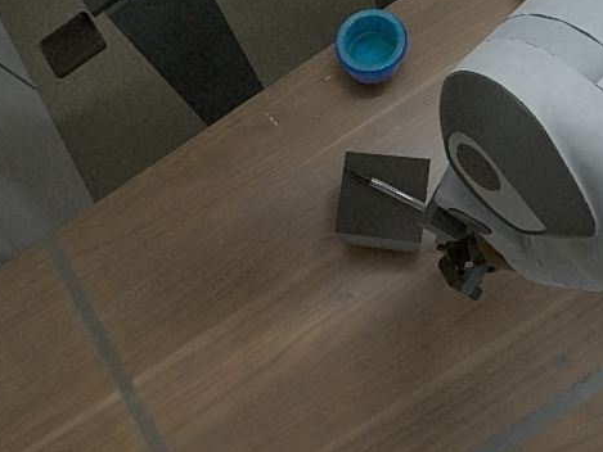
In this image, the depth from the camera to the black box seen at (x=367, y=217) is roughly 0.64 m.
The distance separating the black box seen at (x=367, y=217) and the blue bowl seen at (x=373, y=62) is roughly 0.21 m.
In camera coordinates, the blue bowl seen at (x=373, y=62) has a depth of 0.74 m.
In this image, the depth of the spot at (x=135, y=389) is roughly 0.72 m.
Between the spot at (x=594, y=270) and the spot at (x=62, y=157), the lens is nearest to the spot at (x=594, y=270).
